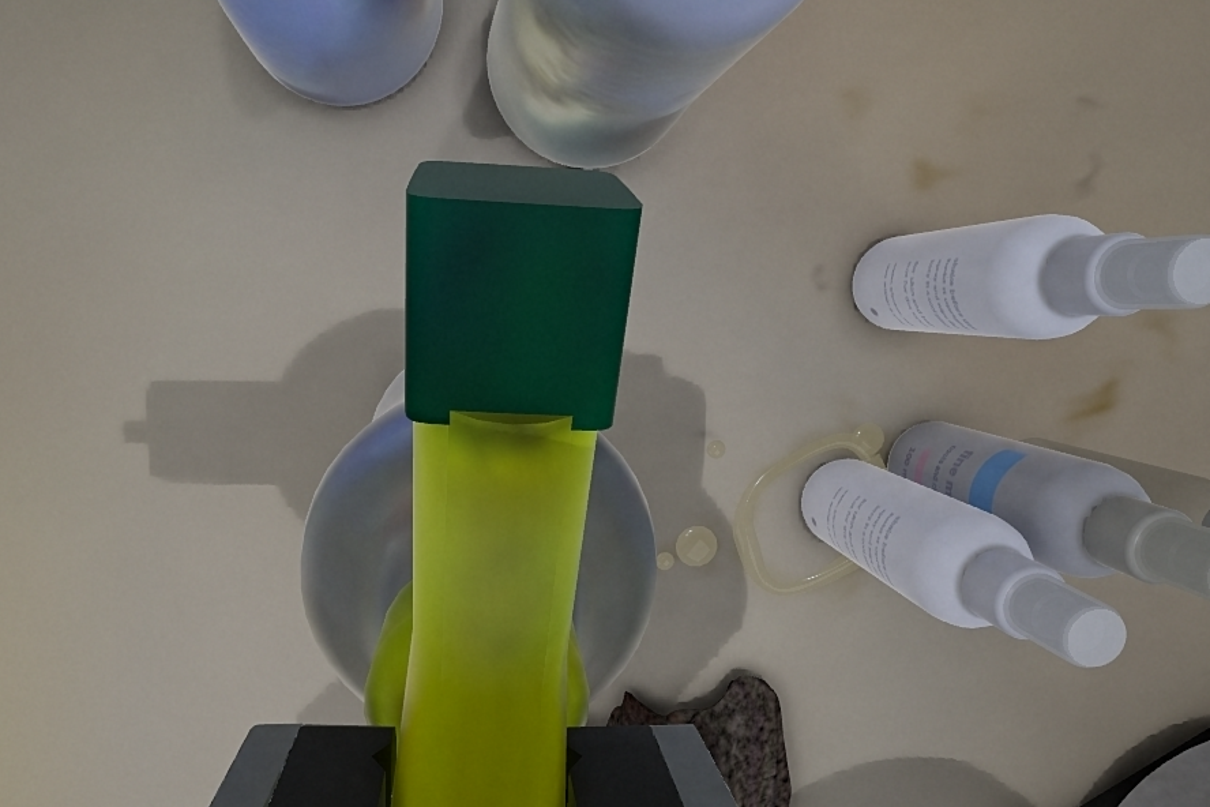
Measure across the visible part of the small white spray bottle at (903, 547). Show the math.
Physical size ≈ 3.5 cm
Endpoints: (883, 580), (938, 492)
Size in the image = √((938 − 883)² + (580 − 492)²) = 104 px
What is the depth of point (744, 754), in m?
0.321
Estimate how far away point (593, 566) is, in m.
0.137
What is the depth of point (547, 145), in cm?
27.6
